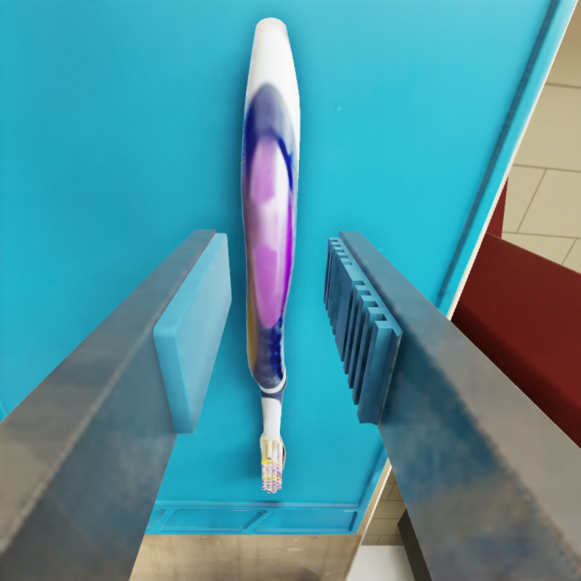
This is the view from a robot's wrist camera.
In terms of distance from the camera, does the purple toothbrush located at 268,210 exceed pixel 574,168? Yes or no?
No.

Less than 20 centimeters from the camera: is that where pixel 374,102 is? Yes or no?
Yes.

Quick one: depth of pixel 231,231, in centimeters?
10.4

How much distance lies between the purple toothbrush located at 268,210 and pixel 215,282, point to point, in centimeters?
3.4

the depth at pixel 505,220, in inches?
38.1

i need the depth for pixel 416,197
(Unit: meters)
0.101

